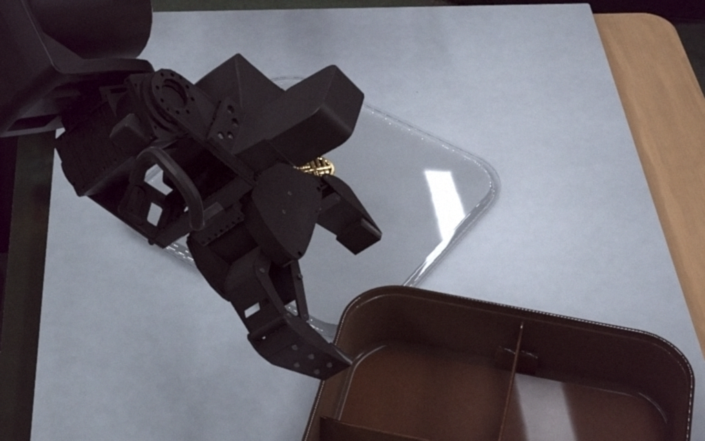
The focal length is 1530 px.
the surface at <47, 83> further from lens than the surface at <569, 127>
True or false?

False.

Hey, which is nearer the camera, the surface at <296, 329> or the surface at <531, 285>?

the surface at <296, 329>

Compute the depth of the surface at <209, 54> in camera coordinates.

The depth is 1.44 meters.

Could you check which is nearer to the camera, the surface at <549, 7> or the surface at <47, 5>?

It looks like the surface at <47, 5> is nearer.

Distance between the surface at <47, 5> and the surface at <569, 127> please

About 0.61 meters apart.

